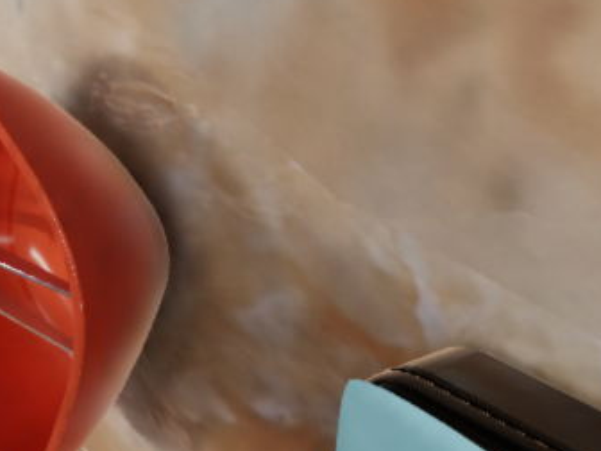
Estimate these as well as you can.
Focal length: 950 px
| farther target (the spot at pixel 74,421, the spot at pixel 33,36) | spot at pixel 33,36 |
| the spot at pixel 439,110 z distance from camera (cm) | 16.0 |
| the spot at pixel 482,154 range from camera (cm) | 15.4 |
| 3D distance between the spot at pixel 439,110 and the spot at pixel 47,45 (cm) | 13.2 |
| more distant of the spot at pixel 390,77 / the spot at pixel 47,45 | spot at pixel 47,45 |
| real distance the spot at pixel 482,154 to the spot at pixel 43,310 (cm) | 15.4 |
